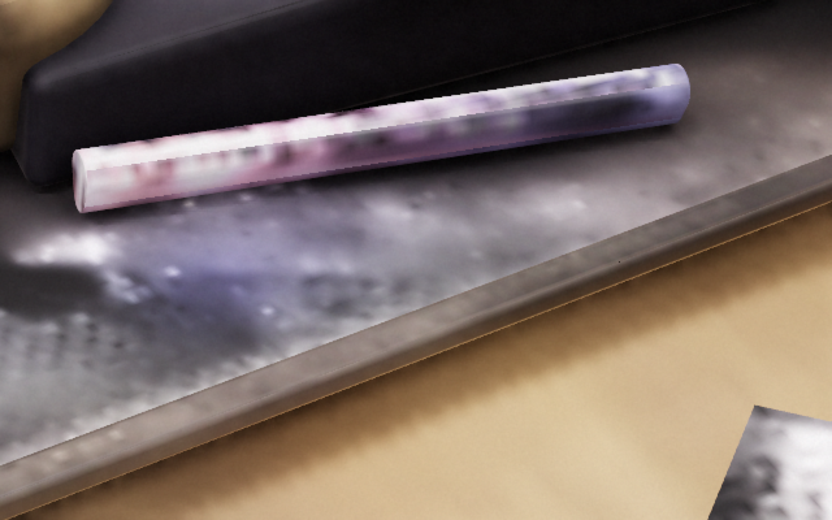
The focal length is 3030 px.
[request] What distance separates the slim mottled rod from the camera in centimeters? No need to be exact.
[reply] 56cm
